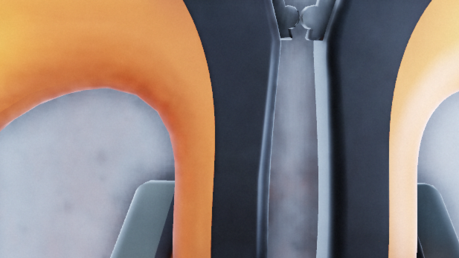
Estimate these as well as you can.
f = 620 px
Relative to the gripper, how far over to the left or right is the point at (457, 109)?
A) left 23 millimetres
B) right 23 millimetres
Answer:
B
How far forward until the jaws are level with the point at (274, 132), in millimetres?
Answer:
8 millimetres
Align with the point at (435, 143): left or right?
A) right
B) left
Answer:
A
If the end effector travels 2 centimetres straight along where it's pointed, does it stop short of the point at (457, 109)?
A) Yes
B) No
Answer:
B
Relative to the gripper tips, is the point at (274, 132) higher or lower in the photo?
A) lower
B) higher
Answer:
B
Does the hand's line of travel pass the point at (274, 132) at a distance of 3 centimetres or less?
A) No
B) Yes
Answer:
B
